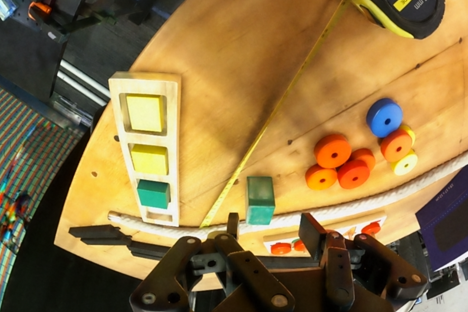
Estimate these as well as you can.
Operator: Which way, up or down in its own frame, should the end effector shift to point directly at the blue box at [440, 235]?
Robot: down
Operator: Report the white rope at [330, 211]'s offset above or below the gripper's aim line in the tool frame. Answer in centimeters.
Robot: down 3.4 centimeters
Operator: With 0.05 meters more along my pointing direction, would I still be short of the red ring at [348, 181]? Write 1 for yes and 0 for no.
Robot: 0
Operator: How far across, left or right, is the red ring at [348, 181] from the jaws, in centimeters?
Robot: right 9.1 centimeters
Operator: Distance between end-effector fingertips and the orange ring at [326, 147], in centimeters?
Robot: 8.4 centimeters
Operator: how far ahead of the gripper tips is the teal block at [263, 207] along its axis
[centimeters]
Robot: 3.4 centimeters
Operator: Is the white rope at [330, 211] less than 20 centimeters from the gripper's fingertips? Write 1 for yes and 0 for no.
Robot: 1
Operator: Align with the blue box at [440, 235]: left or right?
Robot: right
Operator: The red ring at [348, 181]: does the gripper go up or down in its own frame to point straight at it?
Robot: up
